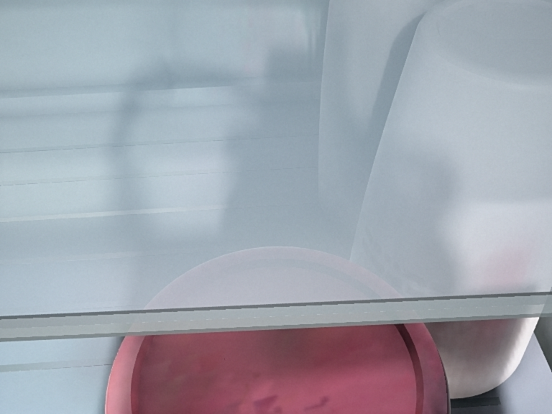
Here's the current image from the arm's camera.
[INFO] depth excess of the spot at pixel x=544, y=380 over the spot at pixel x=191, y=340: 11.1cm
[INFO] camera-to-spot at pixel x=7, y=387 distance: 22.0cm
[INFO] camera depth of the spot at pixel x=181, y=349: 10.5cm
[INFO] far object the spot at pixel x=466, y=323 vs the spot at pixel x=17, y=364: the spot at pixel x=17, y=364
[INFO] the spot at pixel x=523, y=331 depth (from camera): 19.4cm
